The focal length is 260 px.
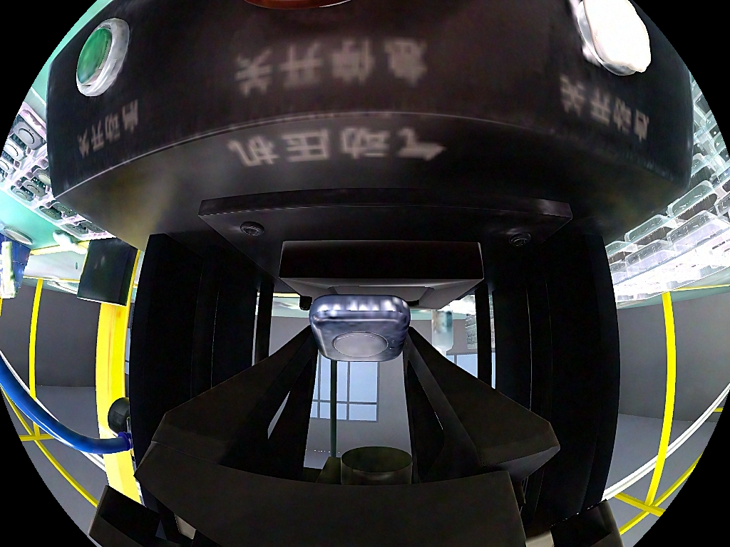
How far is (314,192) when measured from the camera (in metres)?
0.077

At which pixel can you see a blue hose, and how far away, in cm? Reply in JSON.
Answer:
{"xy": [122, 444], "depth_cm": 8.5}

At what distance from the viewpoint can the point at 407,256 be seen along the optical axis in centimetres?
9.7

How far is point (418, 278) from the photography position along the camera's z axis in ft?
0.313

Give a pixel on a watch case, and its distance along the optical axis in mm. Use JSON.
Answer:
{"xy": [376, 319], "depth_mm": 92}

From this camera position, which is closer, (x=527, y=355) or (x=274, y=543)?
(x=274, y=543)

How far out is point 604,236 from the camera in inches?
3.67

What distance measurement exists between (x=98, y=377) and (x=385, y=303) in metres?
0.472

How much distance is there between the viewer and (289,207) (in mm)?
77

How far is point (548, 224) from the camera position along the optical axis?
79 mm

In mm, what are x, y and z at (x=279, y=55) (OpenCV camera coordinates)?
(-19, -49, 42)

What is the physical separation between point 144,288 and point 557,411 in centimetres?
22.0

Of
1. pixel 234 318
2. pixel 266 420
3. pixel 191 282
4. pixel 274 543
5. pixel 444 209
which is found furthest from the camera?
pixel 234 318

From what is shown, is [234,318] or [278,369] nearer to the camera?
[278,369]

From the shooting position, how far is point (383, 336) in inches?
3.94

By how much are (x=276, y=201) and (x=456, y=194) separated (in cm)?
5.6

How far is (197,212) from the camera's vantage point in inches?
3.47

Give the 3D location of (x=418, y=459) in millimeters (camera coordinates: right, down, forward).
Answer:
(19, 66, 76)

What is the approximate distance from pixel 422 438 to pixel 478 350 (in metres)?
0.111
